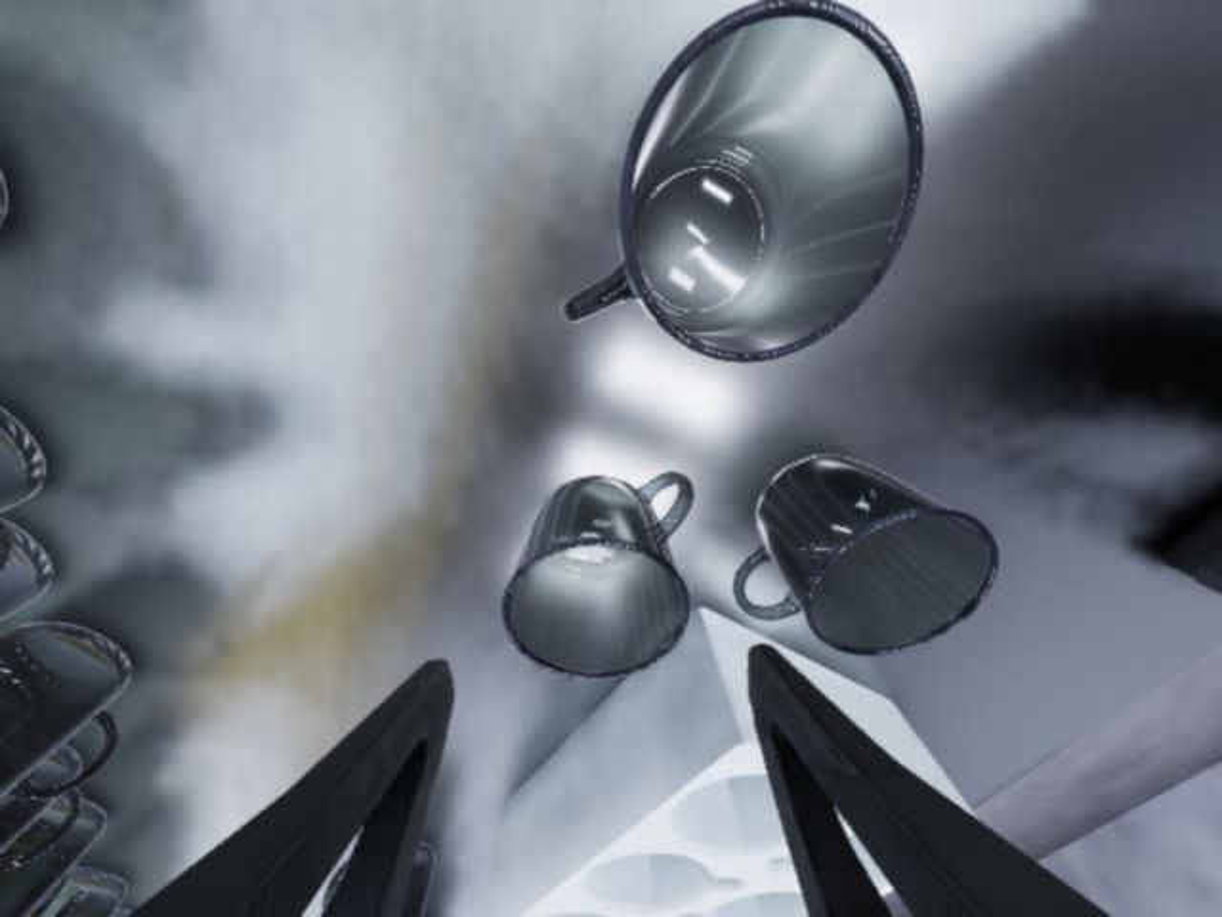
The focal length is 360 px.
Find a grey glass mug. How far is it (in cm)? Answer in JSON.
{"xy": [898, 554], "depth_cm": 13.4}
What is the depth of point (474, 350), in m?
0.120
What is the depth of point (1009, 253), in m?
0.114
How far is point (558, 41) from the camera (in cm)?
9.1
